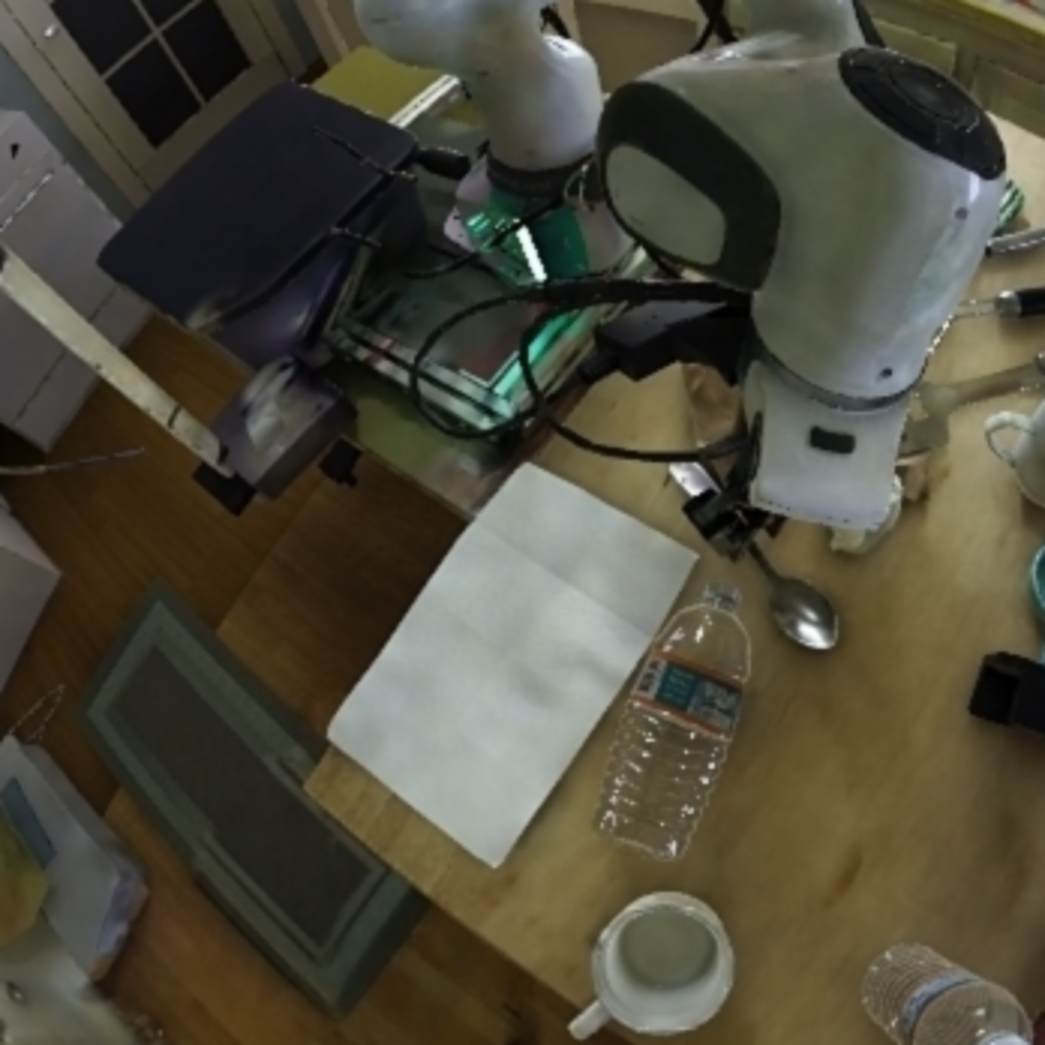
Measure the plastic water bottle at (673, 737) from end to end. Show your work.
Physical span: about 19.3 cm
Opposite edges: (635, 852), (725, 582)
Span in pixels = sqrt((725 - 635)^2 + (852 - 582)^2) = 285 px
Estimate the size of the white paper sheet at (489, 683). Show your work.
Physical span: about 27.7 cm
Opposite edges: (408, 802), (611, 507)
Span in pixels = sqrt((611 - 408)^2 + (802 - 507)^2) = 358 px
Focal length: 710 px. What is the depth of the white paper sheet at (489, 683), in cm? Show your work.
Depth = focal length * physical span / span in pixels = 710 * 27.7 / 358 = 54.9 cm
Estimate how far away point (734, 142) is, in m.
0.232
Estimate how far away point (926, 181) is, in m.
0.191
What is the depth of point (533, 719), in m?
0.519
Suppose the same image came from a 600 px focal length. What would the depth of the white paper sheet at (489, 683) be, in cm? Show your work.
Depth = focal length * physical span / span in pixels = 600 * 27.7 / 358 = 46.4 cm
